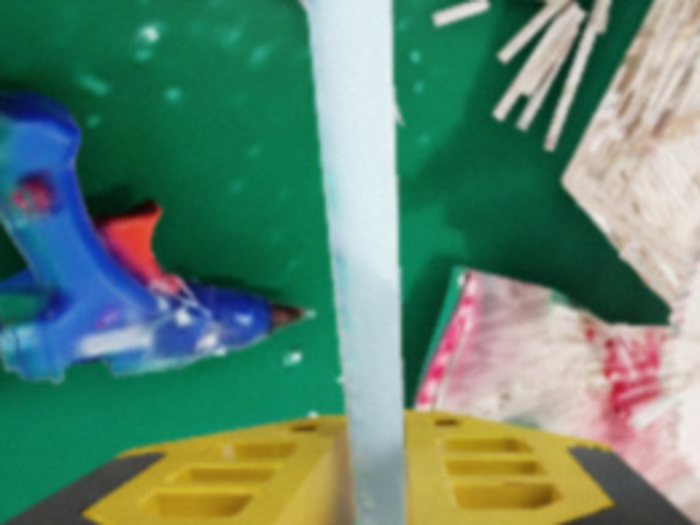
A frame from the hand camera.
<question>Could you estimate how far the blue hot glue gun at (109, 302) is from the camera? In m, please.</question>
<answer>0.311 metres or so.</answer>
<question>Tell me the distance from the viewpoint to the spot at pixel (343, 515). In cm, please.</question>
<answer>Maybe 12.5 centimetres.</answer>
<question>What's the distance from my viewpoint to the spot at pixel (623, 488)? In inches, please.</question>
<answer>The camera is 3.4 inches from the spot at pixel (623, 488).</answer>
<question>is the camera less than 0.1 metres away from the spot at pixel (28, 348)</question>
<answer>No</answer>
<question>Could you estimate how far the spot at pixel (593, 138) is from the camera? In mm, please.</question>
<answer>392 millimetres, roughly.</answer>
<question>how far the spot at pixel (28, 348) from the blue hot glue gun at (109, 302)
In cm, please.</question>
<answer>About 3.0 centimetres.</answer>
